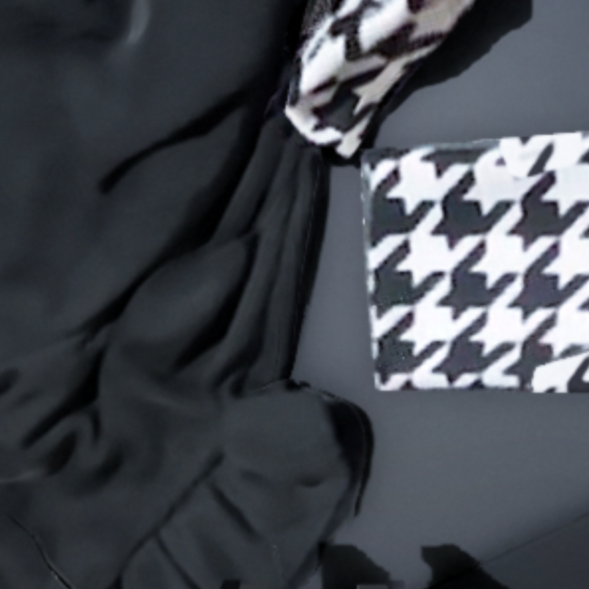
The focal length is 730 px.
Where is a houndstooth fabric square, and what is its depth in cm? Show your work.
Location: (451, 292)
Edge pixels: (518, 136), (518, 392)
Size in the image = 392 - 136 = 256 px
Actual size: about 7.9 cm
Distance from the camera = focal length * actual size / size in the image = 730 * 7.9 / 256 = 22.5 cm
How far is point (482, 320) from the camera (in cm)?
22.5
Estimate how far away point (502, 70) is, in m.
0.211
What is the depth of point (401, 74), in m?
0.204
